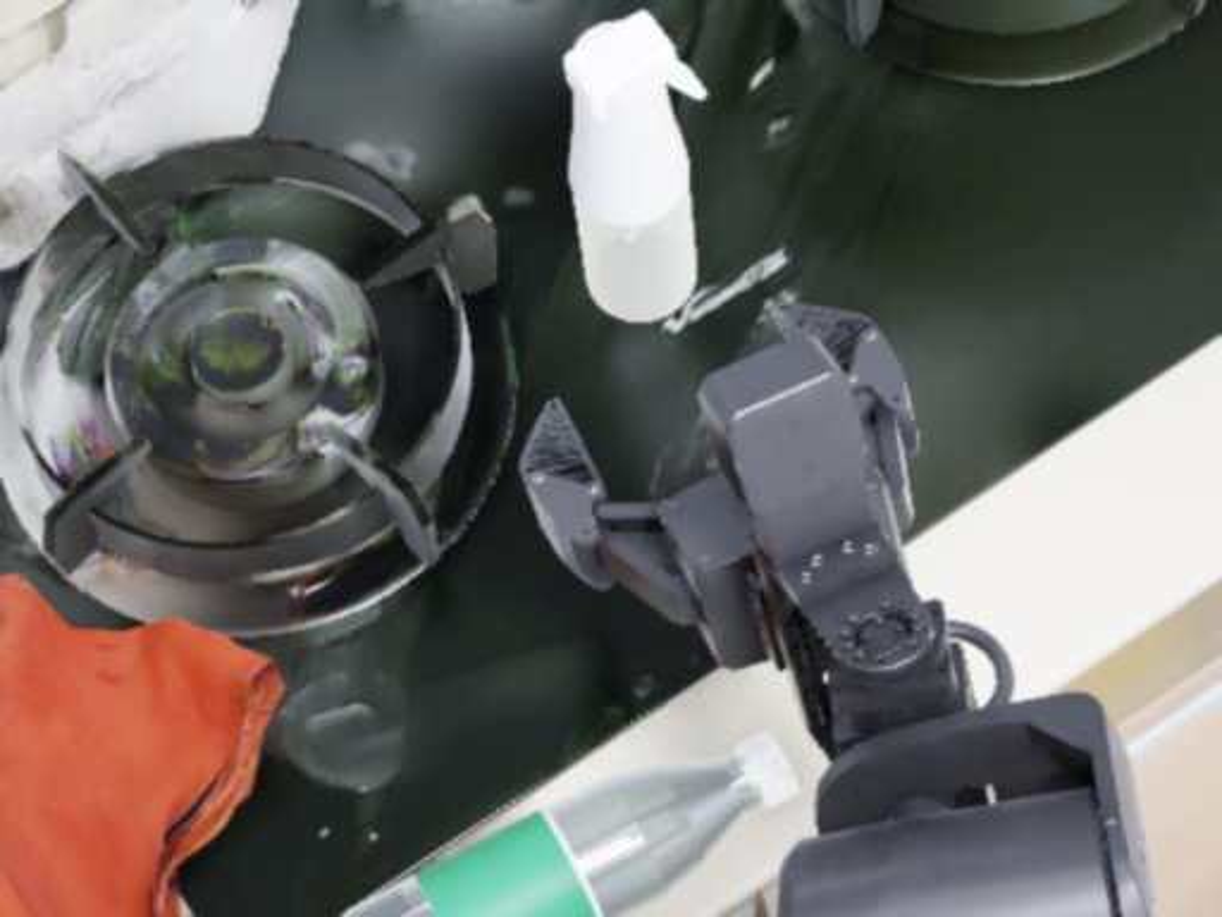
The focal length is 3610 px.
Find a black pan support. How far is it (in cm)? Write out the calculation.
Location: (457, 247)
Edge pixels: (7, 368), (470, 354)
Size in pixels = sqrt((470 - 7)**2 + (368 - 354)**2) = 463 px
Real size ~ 20.3 cm
Distance = focal length * real size / size in pixels = 3610 * 20.3 / 463 = 158.3 cm
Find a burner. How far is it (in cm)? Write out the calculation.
Location: (223, 438)
Edge pixels: (105, 374), (384, 374)
Size in pixels = 384 - 105 = 279 px
Real size ~ 12.0 cm
Distance = focal length * real size / size in pixels = 3610 * 12.0 / 279 = 155.3 cm
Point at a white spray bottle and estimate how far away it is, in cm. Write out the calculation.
Location: (636, 285)
Edge pixels: (585, 263), (694, 247)
Size in pixels = sqrt((694 - 585)**2 + (263 - 247)**2) = 110 px
Real size ~ 4.8 cm
Distance = focal length * real size / size in pixels = 3610 * 4.8 / 110 = 157.5 cm
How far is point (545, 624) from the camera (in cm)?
153.7
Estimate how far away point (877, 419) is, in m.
1.383
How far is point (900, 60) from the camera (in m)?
1.634
